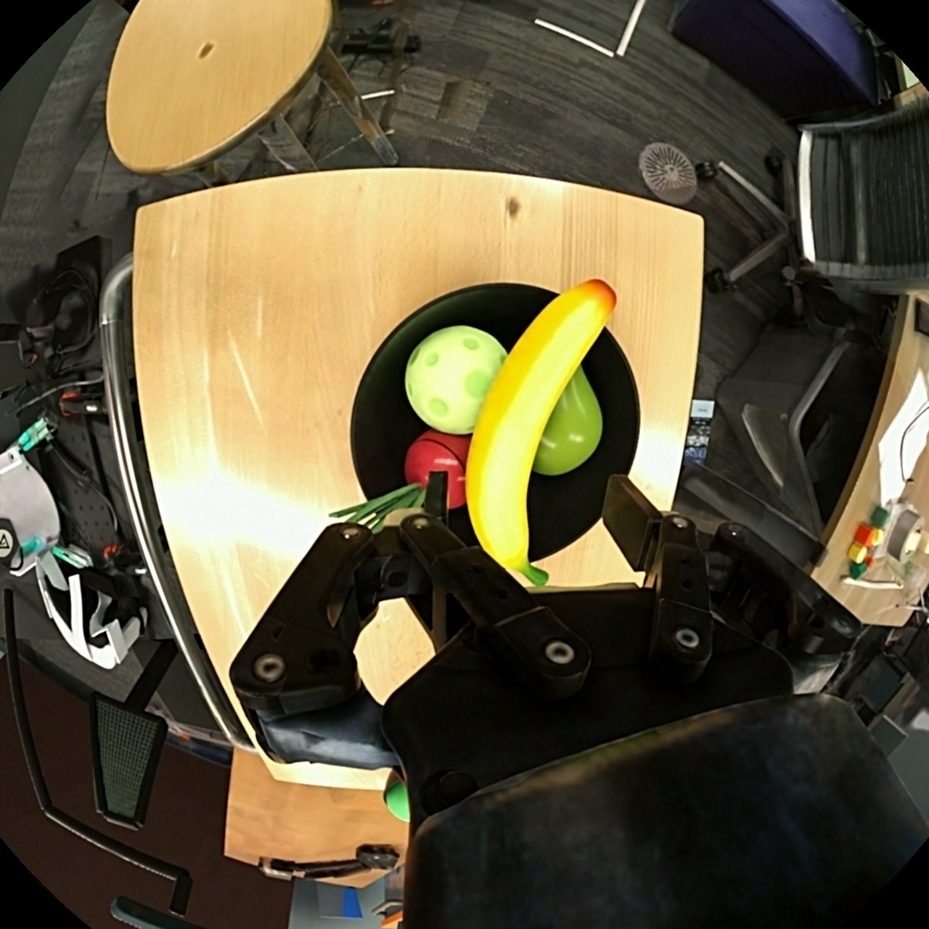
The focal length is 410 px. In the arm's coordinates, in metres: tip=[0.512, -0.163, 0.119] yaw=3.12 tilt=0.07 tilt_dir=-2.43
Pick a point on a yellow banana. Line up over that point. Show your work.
Yellow banana: pixel (571, 318)
Going straight down, the gripper lands at: (506, 459)
Gap right in the image: about 0.026 m
Gap up in the image: about 0.071 m
Image right, in the arm's axes = (cos(yaw), sin(yaw)) = (cos(3.12), sin(3.12)) = (-1.000, 0.022)
Image up, in the arm's axes = (-sin(yaw), cos(yaw)) = (-0.022, -1.000)
Move = gap right * image right + gap up * image up = 0.026 * (-1.000, 0.022) + 0.071 * (-0.022, -1.000) = (-0.028, -0.070) m
Goal = tip + move = (0.512, -0.163) + (-0.028, -0.070) = (0.484, -0.233) m
Length of the move = sqrt((-0.028)^2 + (-0.070)^2) = 0.075 m
Lined up before the move (within 0.02 m)? 0.075 >= 0.02, so no
